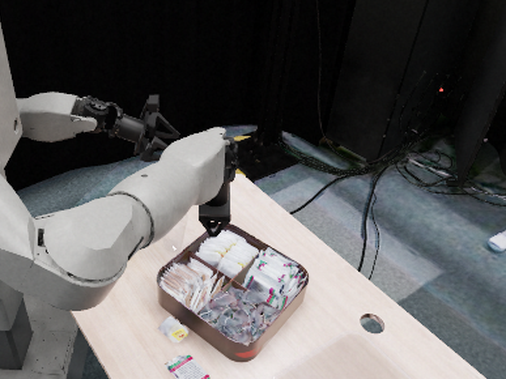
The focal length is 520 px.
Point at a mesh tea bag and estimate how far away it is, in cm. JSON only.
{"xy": [221, 298], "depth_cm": 104.2}
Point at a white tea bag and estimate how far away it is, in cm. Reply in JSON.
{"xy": [177, 329], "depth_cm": 105.1}
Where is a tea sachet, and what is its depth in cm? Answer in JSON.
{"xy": [198, 377], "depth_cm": 97.3}
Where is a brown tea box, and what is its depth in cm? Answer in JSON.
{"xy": [196, 327], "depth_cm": 103.5}
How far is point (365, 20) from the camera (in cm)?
219.2
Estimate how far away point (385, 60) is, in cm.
219.9
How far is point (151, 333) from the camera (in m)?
1.051
